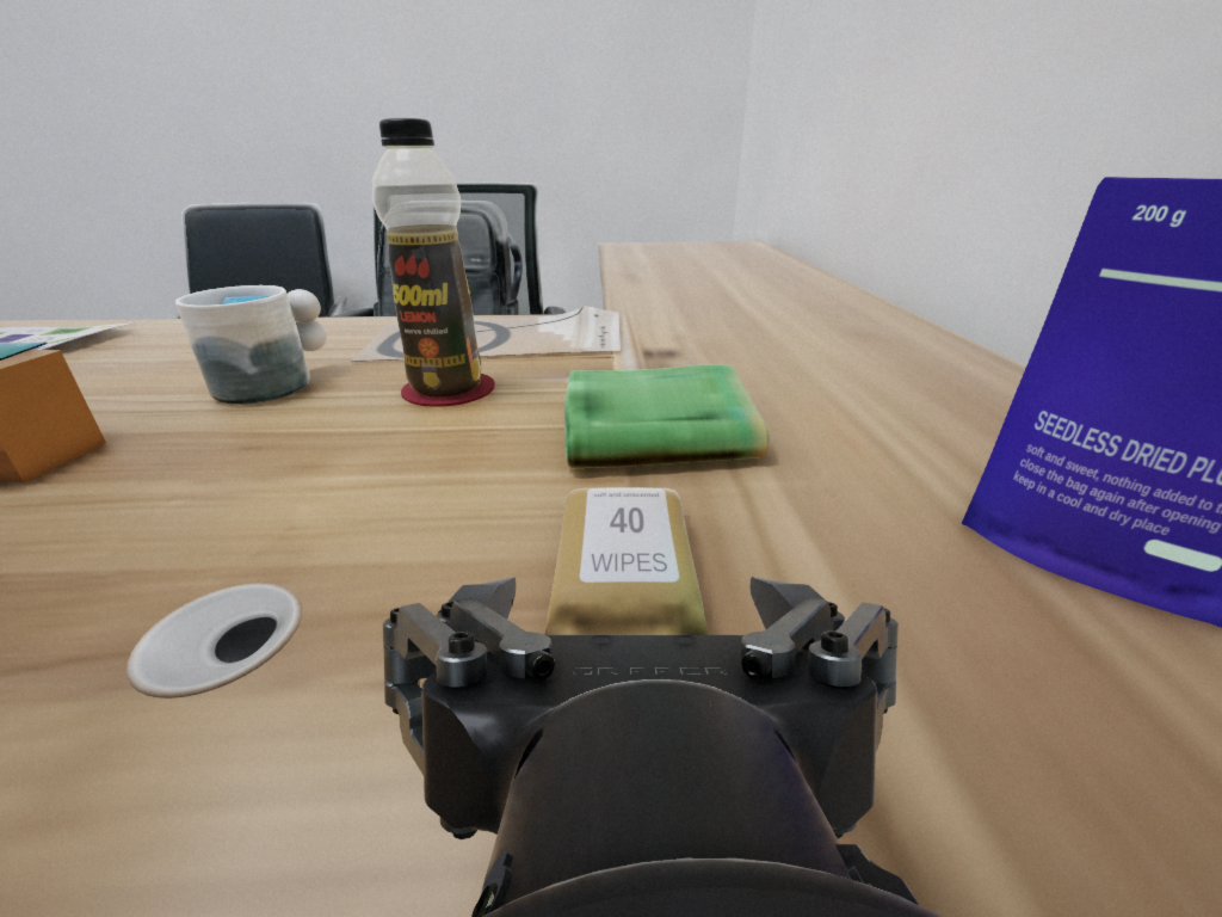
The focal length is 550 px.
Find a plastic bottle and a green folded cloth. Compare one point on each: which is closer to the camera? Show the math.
Plastic bottle: pixel (430, 244), depth ~ 46.8 cm
Green folded cloth: pixel (636, 424), depth ~ 41.4 cm
Depths: 41.4 < 46.8
Closer to the camera: green folded cloth
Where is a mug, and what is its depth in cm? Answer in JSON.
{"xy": [267, 334], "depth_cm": 51.1}
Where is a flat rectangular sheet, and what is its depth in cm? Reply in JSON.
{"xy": [580, 322], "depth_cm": 75.9}
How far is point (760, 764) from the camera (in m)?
0.070
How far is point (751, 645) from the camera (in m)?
0.116
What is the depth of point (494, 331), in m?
0.735
